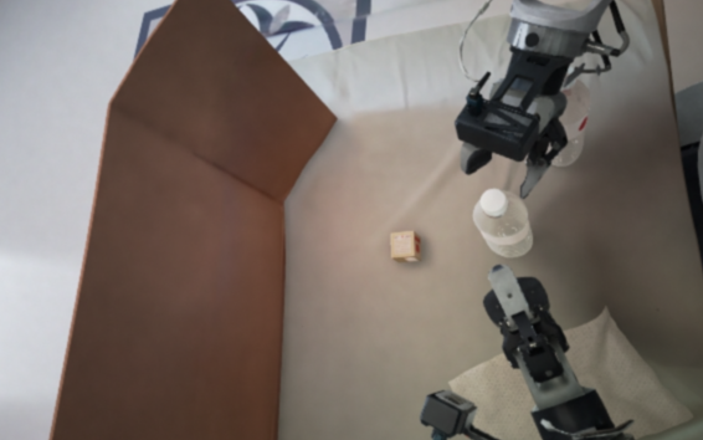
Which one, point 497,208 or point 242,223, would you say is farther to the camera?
point 242,223

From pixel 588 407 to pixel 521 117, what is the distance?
9.52 inches

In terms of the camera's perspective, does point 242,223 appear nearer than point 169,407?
No

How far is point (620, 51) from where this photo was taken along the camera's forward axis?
40.5 cm

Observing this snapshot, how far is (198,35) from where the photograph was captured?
2.094 ft

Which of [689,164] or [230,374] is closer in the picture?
[230,374]

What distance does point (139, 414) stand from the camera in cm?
56.6

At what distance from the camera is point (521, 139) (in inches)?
14.82

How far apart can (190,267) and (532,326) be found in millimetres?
497

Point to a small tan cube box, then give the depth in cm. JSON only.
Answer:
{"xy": [400, 247], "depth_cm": 77.4}

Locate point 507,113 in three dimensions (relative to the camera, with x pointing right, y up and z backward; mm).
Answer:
(138, 94, -394)

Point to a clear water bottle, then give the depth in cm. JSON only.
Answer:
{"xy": [512, 234], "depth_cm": 58.5}

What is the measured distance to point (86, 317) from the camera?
0.519m

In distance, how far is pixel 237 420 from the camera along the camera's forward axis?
28.60 inches

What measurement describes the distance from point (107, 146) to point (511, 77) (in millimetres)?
483

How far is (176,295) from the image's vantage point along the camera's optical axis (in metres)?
0.644

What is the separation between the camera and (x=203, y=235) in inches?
27.90

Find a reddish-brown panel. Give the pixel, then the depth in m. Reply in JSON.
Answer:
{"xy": [165, 337], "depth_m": 0.617}

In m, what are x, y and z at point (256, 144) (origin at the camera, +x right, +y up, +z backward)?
(-0.171, 0.136, -0.823)

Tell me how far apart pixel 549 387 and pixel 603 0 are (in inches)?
13.02
